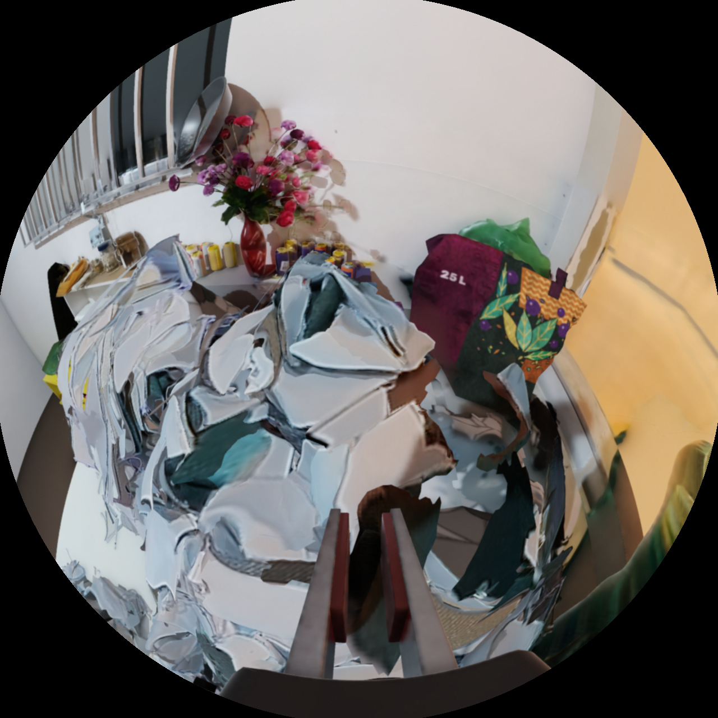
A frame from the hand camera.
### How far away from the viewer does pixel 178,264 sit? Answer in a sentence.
It's 30.1 centimetres away.

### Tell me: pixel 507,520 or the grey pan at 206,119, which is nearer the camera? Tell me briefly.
Going with pixel 507,520.

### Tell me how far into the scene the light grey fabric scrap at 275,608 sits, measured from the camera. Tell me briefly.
12.4 centimetres.

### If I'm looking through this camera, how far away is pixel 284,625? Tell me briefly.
Roughly 11.7 centimetres from the viewpoint.

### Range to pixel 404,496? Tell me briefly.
14.8 centimetres or so.

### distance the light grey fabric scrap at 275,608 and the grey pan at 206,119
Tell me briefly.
About 86.9 centimetres.

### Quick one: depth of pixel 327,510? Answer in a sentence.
Pixel 327,510 sits about 17.0 centimetres away.

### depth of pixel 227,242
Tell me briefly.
Around 57.3 centimetres.

